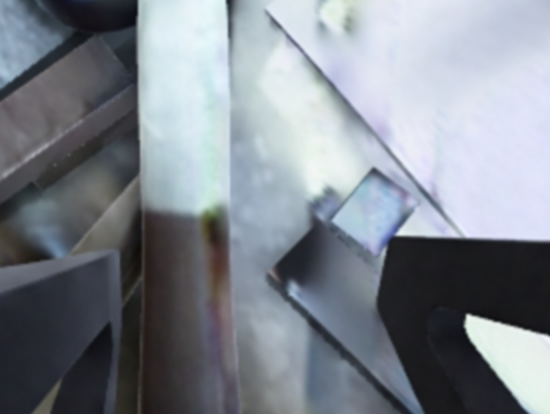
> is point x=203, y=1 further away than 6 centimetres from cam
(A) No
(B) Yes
(B)
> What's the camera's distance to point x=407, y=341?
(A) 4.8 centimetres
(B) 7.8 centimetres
(B)
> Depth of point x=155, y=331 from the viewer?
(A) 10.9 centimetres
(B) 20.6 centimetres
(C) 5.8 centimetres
(A)
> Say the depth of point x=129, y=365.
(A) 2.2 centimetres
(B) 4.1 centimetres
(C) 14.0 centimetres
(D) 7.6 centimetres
(C)
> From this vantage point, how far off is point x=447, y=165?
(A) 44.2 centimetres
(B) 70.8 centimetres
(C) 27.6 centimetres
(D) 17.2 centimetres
(D)
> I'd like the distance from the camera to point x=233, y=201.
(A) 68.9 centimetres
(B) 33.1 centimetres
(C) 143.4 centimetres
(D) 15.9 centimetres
(D)
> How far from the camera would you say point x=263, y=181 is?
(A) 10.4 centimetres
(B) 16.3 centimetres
(B)
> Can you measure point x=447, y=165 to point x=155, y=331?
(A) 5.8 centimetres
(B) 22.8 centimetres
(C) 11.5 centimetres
(C)
